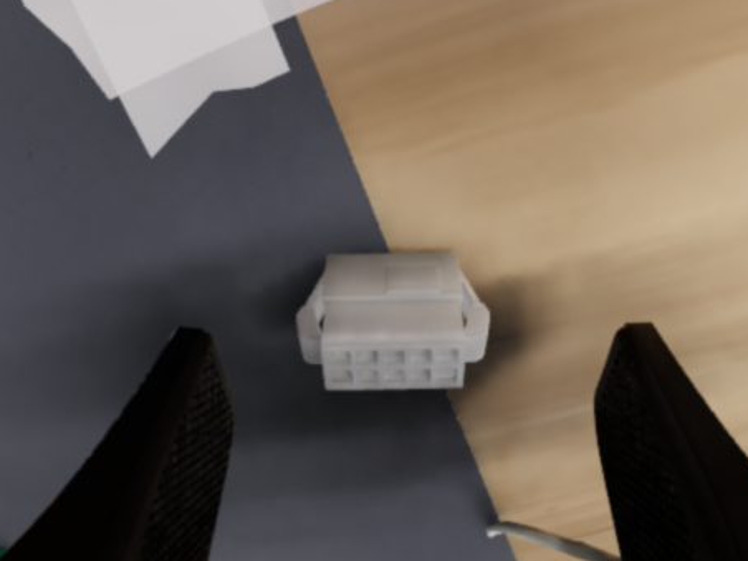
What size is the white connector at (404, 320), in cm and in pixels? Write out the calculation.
True size ≈ 3.2 cm
Opposite edges: (296, 323), (489, 319)
Apparent size = √((489 − 296)² + (323 − 319)²) = 193 px
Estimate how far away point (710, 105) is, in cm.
10.5
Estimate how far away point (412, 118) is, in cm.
10.7
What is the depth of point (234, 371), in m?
0.136
